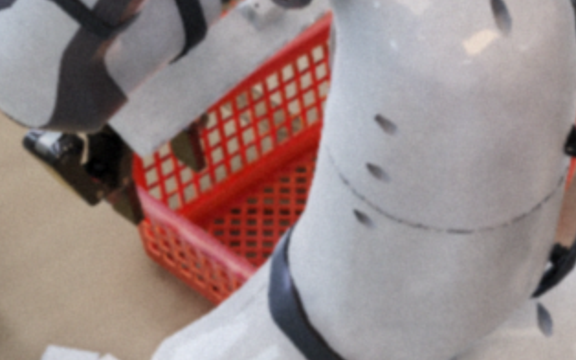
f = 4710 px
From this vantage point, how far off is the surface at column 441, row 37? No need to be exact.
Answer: 2.0 metres
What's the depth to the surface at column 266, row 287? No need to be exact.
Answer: 2.1 metres
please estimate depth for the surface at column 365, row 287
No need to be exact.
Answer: 2.1 metres
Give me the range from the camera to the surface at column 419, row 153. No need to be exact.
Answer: 2.0 metres
